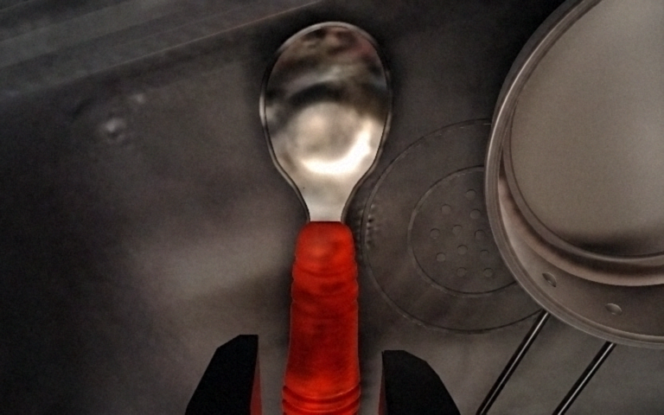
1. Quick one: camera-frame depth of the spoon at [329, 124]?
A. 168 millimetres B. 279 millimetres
A
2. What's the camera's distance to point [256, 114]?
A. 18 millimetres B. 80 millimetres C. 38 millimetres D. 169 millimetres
D
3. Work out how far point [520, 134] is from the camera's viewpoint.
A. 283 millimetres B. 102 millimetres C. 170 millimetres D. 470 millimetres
C
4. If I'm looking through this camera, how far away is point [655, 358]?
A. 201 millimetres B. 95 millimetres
A
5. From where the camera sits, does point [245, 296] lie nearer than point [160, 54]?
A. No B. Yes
A
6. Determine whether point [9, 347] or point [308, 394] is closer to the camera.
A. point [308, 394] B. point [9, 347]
B
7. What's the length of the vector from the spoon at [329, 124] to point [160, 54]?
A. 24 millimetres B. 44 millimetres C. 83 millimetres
B
